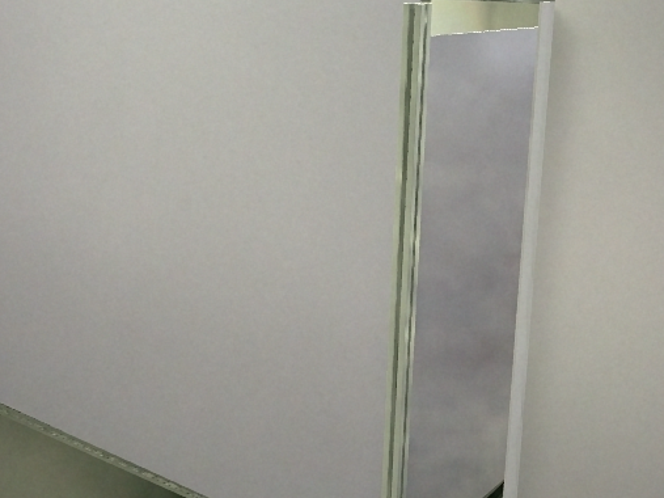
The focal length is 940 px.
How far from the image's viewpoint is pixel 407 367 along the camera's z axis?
4.840ft

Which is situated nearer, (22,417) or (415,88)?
(415,88)

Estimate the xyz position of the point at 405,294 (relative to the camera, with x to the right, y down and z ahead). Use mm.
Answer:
(110, 68, 1419)

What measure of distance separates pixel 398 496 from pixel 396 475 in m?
0.039

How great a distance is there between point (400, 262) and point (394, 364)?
6.55 inches

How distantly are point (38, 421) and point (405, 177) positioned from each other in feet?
3.940

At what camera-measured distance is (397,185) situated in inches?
54.48

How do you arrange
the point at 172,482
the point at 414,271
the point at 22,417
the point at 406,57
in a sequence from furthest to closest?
the point at 22,417 → the point at 172,482 → the point at 414,271 → the point at 406,57

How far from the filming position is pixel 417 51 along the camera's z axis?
4.312 feet

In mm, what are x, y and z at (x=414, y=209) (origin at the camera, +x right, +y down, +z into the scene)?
(121, -59, 1386)

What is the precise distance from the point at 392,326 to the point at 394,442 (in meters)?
0.191

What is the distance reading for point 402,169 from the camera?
1375mm

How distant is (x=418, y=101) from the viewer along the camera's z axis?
133.7 cm

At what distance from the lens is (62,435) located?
212.0cm

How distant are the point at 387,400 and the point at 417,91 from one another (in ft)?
1.595

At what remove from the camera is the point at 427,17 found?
4.313 feet

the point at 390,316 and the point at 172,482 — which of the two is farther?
the point at 172,482

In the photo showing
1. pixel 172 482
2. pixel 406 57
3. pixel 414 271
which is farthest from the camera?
pixel 172 482

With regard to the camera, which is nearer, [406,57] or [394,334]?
[406,57]

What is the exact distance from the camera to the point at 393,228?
4.611ft

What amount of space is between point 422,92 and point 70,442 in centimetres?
122.0

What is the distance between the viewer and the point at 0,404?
2.229m

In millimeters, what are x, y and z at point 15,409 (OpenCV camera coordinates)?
(-745, 377, 2202)
